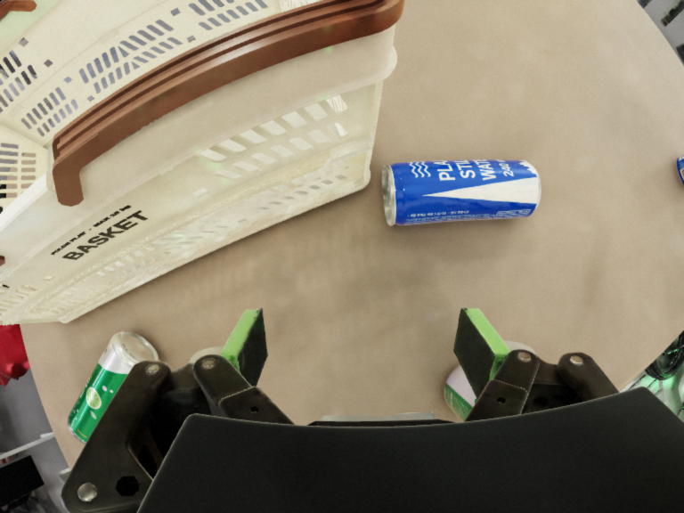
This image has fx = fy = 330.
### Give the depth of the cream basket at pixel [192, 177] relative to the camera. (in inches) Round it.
Maybe 6 inches.

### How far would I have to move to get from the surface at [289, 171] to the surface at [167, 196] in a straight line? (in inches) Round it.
About 3 inches apart.

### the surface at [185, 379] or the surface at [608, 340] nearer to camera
It looks like the surface at [185, 379] is nearer.

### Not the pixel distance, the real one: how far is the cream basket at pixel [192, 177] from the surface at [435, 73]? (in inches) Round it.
~11 inches

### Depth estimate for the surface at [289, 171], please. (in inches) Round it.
It's 8 inches away.

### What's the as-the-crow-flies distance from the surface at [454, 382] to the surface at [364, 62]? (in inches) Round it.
About 9 inches.

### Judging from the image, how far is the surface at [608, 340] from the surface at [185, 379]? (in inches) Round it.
Looks like 15 inches.

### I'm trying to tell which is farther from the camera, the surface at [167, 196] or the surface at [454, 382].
That would be the surface at [454, 382].

